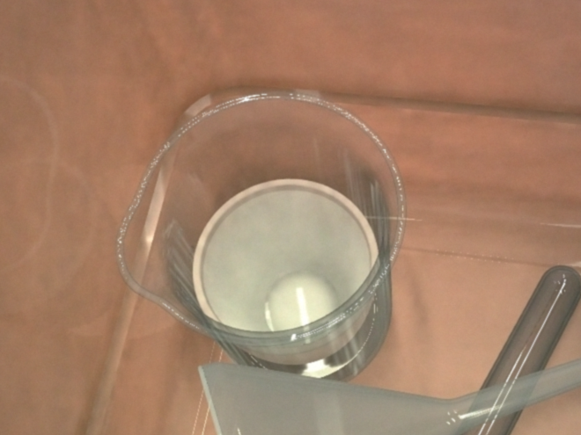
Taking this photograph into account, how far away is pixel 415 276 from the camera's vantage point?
0.229 metres

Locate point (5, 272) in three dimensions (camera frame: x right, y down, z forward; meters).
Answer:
(-0.052, 0.010, 0.146)

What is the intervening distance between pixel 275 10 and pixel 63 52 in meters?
0.053

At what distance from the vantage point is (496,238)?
232mm

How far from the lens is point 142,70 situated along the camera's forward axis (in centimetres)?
19.0

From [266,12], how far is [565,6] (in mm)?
67

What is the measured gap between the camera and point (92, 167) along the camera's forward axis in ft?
0.568

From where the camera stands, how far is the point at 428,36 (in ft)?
0.604

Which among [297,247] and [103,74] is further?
[297,247]

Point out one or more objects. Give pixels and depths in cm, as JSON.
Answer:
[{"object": "translucent plastic funnel", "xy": [259, 428], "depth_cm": 16.4}, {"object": "clear test tube", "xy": [546, 298], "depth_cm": 21.1}]

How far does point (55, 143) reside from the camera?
0.158 meters

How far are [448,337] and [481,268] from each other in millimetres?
22

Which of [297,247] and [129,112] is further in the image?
[297,247]

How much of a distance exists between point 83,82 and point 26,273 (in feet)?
0.136

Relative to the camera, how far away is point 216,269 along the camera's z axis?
20.7cm

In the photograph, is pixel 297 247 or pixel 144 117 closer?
pixel 144 117

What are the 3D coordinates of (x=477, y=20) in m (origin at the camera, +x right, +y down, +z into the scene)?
(0.041, -0.044, 0.176)

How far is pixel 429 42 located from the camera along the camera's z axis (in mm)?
186
